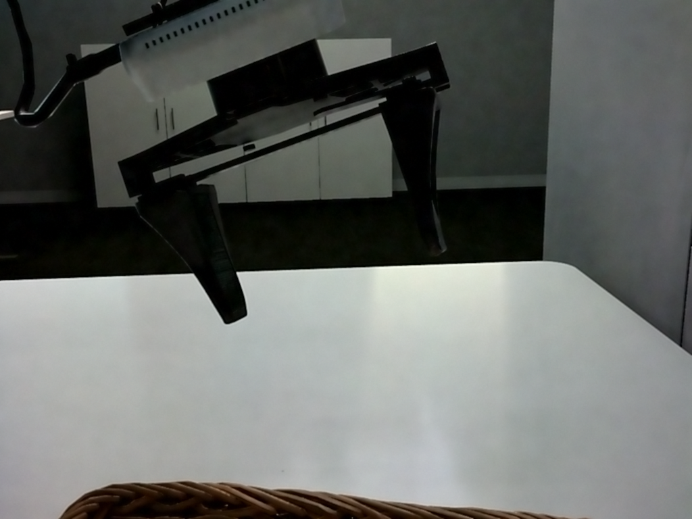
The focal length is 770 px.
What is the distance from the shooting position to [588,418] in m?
0.522

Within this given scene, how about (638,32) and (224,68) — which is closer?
(224,68)

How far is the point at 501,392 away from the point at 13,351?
0.414m

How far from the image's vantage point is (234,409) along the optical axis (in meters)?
0.547

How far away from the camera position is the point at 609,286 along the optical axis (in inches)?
33.41

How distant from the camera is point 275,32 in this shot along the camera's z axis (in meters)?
0.283

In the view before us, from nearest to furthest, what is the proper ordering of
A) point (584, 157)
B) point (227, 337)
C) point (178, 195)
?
point (178, 195) → point (227, 337) → point (584, 157)

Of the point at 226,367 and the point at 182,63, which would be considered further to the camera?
the point at 226,367

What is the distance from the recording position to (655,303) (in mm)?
738

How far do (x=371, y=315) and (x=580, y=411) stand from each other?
0.252 metres

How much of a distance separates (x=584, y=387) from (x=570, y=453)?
0.103m

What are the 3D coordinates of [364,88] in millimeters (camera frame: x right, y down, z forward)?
(9, -81, 364)

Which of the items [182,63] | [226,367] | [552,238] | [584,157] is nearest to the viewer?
[182,63]

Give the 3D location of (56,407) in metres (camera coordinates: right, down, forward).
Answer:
(-0.209, 0.107, 0.557)

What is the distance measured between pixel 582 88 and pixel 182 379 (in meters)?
0.590

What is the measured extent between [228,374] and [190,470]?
0.146m

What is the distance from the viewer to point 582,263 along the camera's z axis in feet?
3.050

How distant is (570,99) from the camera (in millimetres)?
954

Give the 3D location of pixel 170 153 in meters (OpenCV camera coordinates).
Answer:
(-0.084, -0.050, 0.368)

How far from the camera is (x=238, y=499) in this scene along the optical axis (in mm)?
307

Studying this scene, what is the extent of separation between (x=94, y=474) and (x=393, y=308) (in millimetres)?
363

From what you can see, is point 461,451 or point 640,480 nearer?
point 640,480

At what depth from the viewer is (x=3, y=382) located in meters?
0.602
